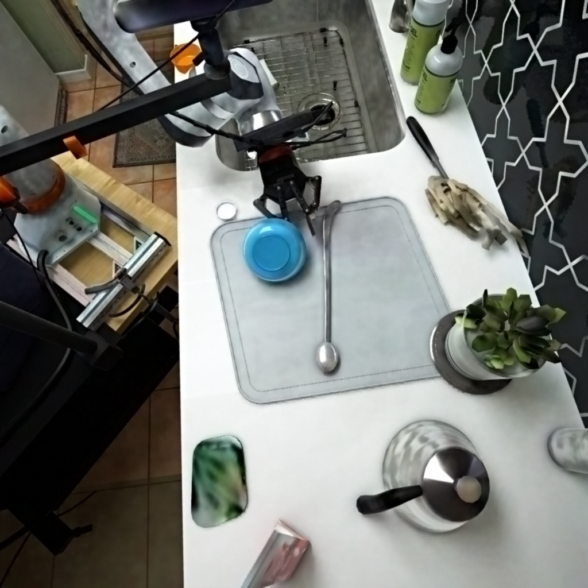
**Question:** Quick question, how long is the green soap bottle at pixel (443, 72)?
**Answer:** approximately 12.2 cm

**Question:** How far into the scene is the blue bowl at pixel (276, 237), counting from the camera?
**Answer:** approximately 66.2 cm

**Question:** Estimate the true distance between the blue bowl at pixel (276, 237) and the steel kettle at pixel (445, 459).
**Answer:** approximately 42.1 cm

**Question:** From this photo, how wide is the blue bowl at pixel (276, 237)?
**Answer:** approximately 11.3 cm

